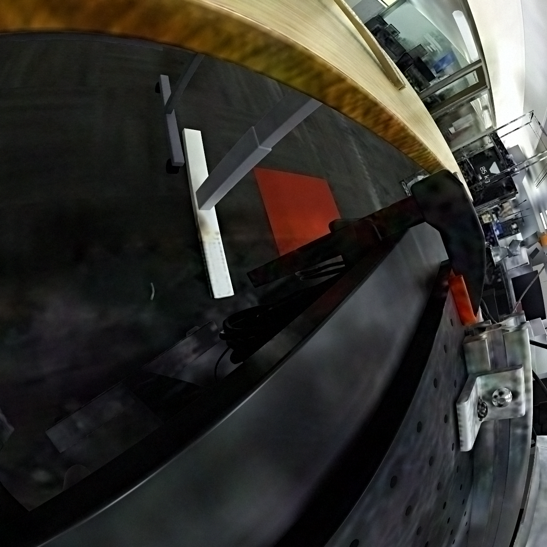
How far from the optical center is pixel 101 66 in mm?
818

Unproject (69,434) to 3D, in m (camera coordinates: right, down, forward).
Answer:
(-0.491, 0.388, 0.427)

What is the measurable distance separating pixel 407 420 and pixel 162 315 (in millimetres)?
829

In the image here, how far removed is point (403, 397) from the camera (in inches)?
3.26

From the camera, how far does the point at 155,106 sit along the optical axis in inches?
38.23

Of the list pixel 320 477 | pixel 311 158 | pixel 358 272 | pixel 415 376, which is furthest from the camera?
pixel 311 158

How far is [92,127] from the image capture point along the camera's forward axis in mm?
764

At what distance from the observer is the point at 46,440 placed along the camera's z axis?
17.50 inches

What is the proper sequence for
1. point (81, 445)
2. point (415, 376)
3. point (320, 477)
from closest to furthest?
point (320, 477), point (415, 376), point (81, 445)

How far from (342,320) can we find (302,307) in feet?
0.31

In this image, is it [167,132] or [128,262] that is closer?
[128,262]

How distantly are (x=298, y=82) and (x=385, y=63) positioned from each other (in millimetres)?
167

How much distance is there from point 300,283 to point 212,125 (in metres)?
0.89

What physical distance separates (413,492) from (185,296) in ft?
2.86

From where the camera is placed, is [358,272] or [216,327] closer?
[358,272]

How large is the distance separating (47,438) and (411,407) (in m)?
0.88

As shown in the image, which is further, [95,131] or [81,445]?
[95,131]

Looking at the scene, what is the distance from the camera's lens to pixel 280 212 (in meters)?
1.27

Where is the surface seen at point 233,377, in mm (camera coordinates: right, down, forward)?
(-12, 30, 72)

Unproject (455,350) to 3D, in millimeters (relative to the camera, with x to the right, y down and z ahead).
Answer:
(103, 43, 123)

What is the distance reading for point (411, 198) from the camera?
148 mm

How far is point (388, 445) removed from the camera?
6.6cm

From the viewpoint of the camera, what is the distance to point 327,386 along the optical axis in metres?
0.07
